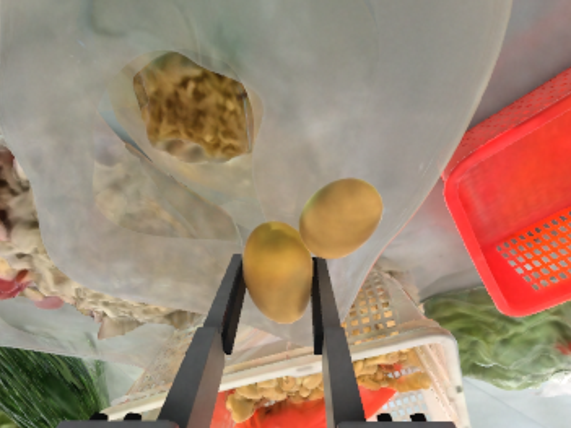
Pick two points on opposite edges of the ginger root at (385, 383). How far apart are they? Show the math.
True size: about 12.3 cm
Endpoints: (362, 385), (430, 380)
Size in pixels = sqrt((430 - 362)^2 + (385 - 380)^2) = 68 px
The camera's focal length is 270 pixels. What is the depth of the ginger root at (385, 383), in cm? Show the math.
Distance from the camera = focal length * true size / size in pixels = 270 * 12.3 / 68 = 48.8 cm
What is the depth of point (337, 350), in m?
0.084
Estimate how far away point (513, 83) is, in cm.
28.8
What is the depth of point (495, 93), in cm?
29.3
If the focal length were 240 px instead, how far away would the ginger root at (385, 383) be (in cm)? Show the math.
Distance from the camera = focal length * true size / size in pixels = 240 * 12.3 / 68 = 43.4 cm
